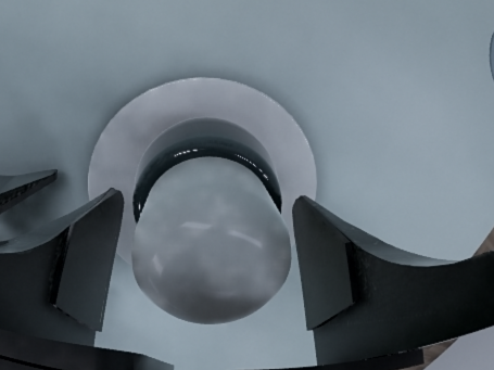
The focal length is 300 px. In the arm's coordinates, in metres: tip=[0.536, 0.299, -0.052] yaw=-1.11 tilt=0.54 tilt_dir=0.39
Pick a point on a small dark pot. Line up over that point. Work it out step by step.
Small dark pot: at (240, 141)
Where the gripper would land: (205, 169)
Offset right in the image ≈ 0.012 m
Offset up in the image ≈ 0.026 m
Image right, in the arm's axes = (cos(yaw), sin(yaw)) = (cos(-1.11), sin(-1.11)) = (0.445, -0.896)
Image up, in the arm's axes = (-sin(yaw), cos(yaw)) = (0.896, 0.445)
Move = offset right × image right + offset up × image up = 0.012 × (0.445, -0.896) + 0.026 × (0.896, 0.445) = (0.029, 0.001) m
Target = tip + move = (0.536, 0.299) + (0.029, 0.001) = (0.565, 0.300) m
Distance to move = √(0.029² + 0.001²) = 0.029 m
Lined up before the move (within 0.02 m)? 0.029 ≥ 0.02, so no
